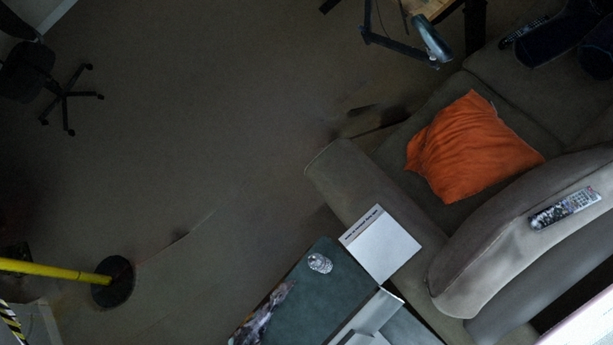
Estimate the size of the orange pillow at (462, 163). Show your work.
True span ≈ 38.2 cm
Endpoints: (433, 191), (505, 124)
Apparent span = √((505 - 433)² + (191 - 124)²) = 98 px
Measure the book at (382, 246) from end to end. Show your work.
True span ≈ 22.7 cm
Endpoints: (358, 219), (400, 266)
Apparent span = √((400 - 358)² + (266 - 219)²) = 63 px
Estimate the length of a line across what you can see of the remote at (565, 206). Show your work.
True span ≈ 20.0 cm
Endpoints: (530, 225), (596, 191)
Apparent span = √((596 - 530)² + (225 - 191)²) = 74 px
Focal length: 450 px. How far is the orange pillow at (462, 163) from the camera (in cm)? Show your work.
Depth = focal length × true span / apparent span = 450 × 38.2 / 98 = 175.4 cm
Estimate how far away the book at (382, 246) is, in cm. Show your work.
Depth = focal length × true span / apparent span = 450 × 22.7 / 63 = 162.1 cm
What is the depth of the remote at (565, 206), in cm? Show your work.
Depth = focal length × true span / apparent span = 450 × 20.0 / 74 = 121.6 cm
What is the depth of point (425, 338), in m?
1.57
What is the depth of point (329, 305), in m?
1.73
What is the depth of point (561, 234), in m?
1.24
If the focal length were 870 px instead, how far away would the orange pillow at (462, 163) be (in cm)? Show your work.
Depth = focal length × true span / apparent span = 870 × 38.2 / 98 = 339.1 cm
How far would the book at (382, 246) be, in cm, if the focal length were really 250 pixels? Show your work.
Depth = focal length × true span / apparent span = 250 × 22.7 / 63 = 90.1 cm
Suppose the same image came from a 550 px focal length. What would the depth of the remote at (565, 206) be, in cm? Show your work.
Depth = focal length × true span / apparent span = 550 × 20.0 / 74 = 148.6 cm
